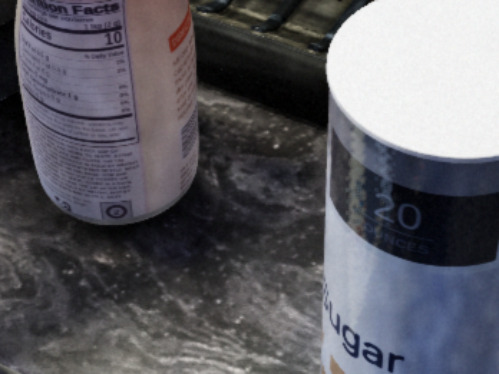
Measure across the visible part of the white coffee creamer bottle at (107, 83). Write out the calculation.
Physical size ≈ 7.2 cm
Edges: (21, 91), (196, 76)
Apparent size = √((196 - 21)² + (91 - 76)²) = 176 px
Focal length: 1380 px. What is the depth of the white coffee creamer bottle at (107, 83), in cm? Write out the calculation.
Distance = focal length × physical size / apparent size = 1380 × 7.2 / 176 = 56.5 cm
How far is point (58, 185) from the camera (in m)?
0.59
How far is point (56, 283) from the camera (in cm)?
58.2
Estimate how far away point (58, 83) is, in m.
0.54
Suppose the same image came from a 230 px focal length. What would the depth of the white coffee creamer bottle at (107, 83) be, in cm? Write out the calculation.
Distance = focal length × physical size / apparent size = 230 × 7.2 / 176 = 9.4 cm
